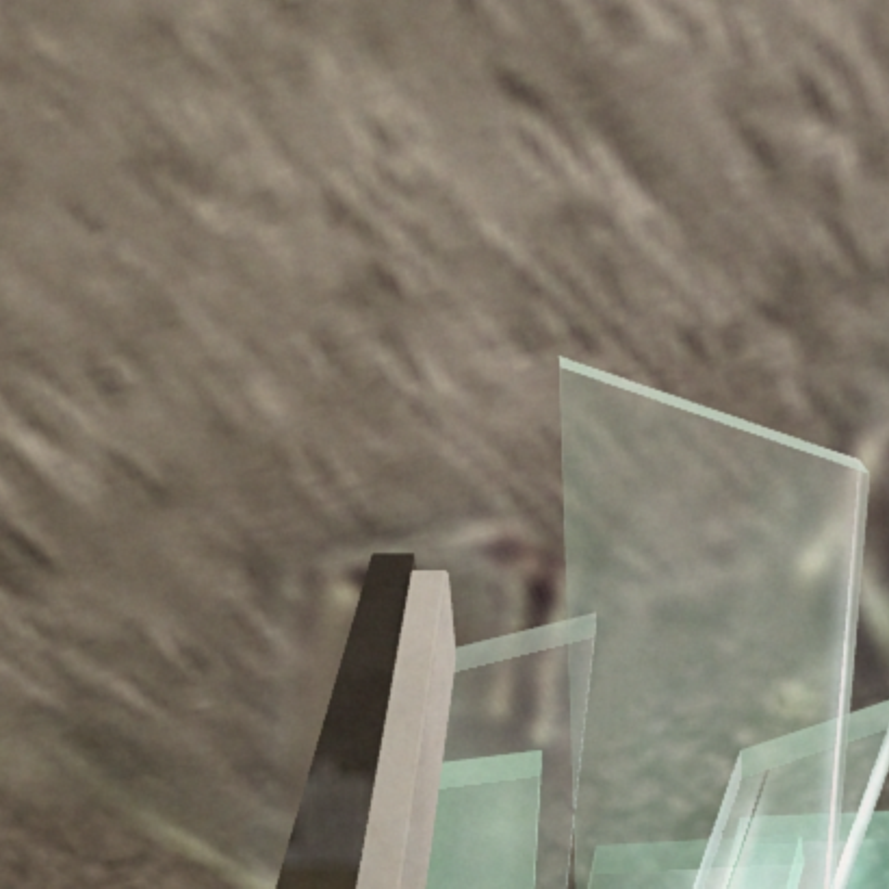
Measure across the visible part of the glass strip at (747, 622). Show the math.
Physical size ≈ 2.7 cm
Edge pixels: (568, 622), (856, 622)
Size in the image = 856 − 568 = 288 px
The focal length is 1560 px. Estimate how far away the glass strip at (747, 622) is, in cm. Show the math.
Depth = focal length × physical size / size in the image = 1560 × 2.7 / 288 = 14.6 cm
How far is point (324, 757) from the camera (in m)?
0.115
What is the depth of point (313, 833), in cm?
10.9
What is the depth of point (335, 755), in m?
0.115
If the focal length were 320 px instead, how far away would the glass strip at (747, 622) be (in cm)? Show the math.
Depth = focal length × physical size / size in the image = 320 × 2.7 / 288 = 3.0 cm
